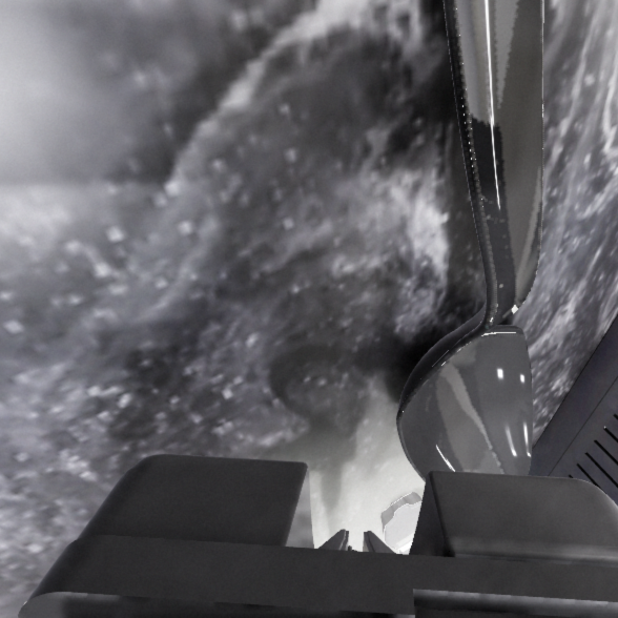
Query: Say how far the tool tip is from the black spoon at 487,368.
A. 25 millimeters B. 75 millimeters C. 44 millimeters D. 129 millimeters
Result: B
